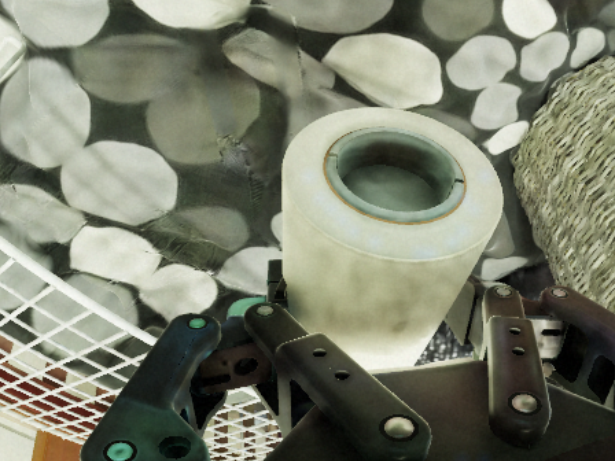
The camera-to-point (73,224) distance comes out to 35.9 cm.
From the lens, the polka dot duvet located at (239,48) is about 28.1 cm away.
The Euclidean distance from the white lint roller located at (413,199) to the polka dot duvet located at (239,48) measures 21.5 cm.
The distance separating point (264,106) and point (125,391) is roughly 27.7 cm.
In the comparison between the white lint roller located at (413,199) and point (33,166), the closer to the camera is the white lint roller located at (413,199).
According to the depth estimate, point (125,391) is 8.0 cm from the camera.
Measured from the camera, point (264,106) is 32.3 cm away.
